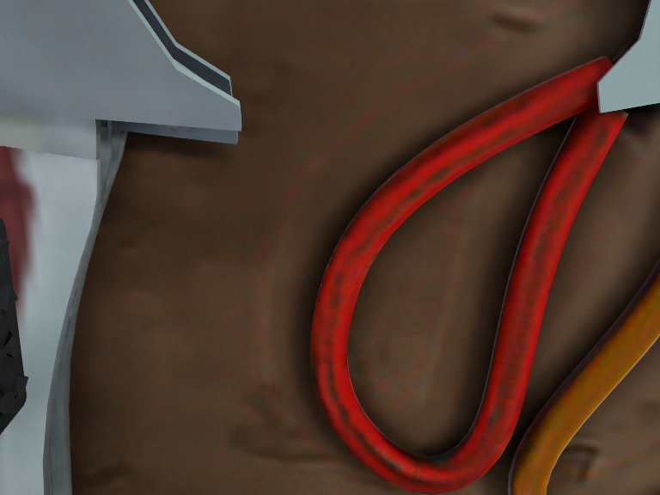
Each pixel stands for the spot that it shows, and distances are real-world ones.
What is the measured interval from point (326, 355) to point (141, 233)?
0.052m

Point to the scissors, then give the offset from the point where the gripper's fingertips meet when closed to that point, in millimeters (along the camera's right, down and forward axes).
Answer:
(475, 145), offset (28, -30, 65)

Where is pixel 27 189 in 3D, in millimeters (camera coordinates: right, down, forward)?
(-56, -11, 138)

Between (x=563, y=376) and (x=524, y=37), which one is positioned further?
(x=563, y=376)

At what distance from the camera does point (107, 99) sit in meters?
0.119

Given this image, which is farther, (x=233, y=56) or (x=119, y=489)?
(x=119, y=489)

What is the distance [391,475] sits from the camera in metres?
0.179

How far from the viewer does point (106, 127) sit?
0.155 metres

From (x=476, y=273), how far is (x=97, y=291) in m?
0.090

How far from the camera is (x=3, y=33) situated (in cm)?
10.8

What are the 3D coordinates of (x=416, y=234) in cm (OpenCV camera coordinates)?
(2.0, -0.3, 17.3)

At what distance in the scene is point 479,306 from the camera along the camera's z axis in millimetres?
177

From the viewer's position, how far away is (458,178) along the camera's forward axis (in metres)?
0.169

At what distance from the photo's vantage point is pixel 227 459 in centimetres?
19.1

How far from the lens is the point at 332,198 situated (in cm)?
17.2

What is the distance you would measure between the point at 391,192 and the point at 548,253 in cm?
3.7
